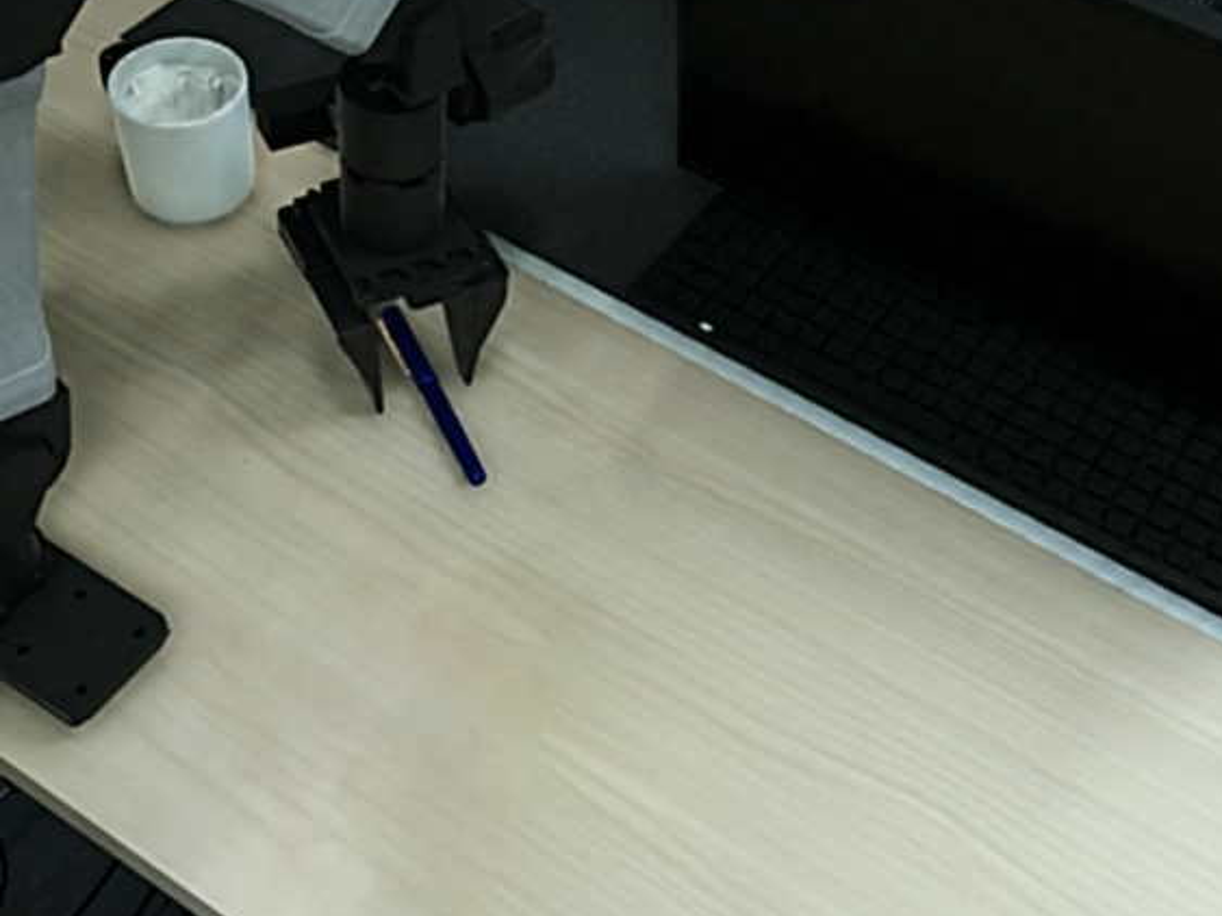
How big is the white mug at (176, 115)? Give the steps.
Physical span ~ 11.6 cm
Opposite edges: (169, 39), (186, 223)
Apparent span = sqrt((186 - 169)**2 + (223 - 39)**2) = 185 px
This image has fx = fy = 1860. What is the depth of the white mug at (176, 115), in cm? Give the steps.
Distance = focal length * physical span / apparent span = 1860 * 11.6 / 185 = 116.6 cm
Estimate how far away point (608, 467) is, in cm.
107.0
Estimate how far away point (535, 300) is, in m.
1.157
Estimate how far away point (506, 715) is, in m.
0.954
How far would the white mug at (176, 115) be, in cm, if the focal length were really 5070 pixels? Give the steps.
Distance = focal length * physical span / apparent span = 5070 * 11.6 / 185 = 317.9 cm
